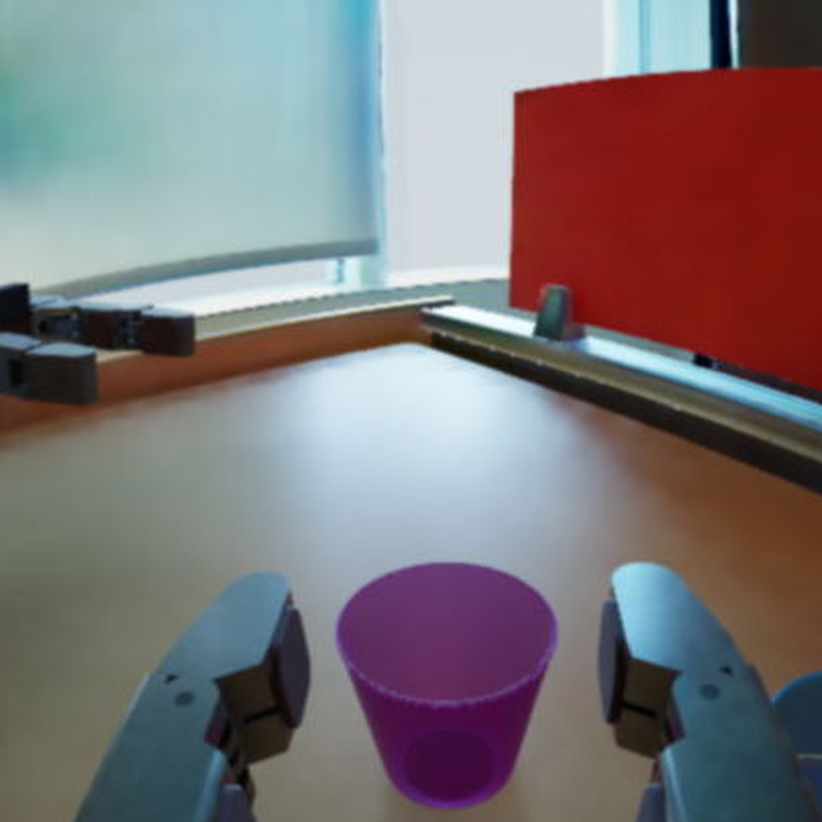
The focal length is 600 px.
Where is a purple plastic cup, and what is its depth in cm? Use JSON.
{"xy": [474, 635], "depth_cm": 25.0}
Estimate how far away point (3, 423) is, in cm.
60.6
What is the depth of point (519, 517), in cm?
44.3
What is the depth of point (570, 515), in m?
0.446
